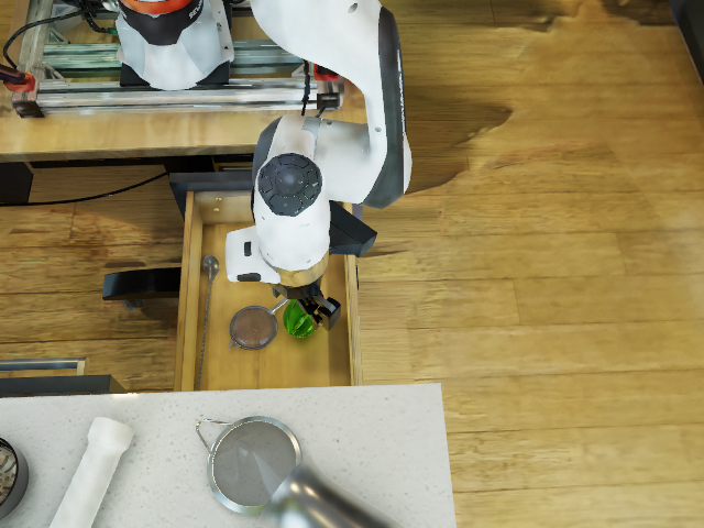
(1) Depth estimate for the rolling pin seen at <117, 437>, please. (in inches)
Solution: Depth: 24.6 inches.
(2) Please identify which of the long bar spoon seen at <209, 263> and the mesh strainer seen at <233, 476> is nearest the camera.
Solution: Looks like the mesh strainer.
(3) Estimate the distance between the camera and the dark round bowl seen at <19, 488>. (in inches)
Solution: I'd say 24.2 inches.
(4) depth from camera for the point at <382, 421>
(in inches)
Solution: I'd say 26.7 inches.
(5) At what distance from the camera does the point at <19, 267> appear, in inches?
Solution: Somewhere near 68.3 inches.
(6) Has the point at <409, 405> got more than 18 inches of space between it and the camera? Answer yes or no.
Solution: Yes
(7) how far away is the point at <536, 190> from the camera in this shot
(in inches)
Solution: Looks like 75.2 inches.
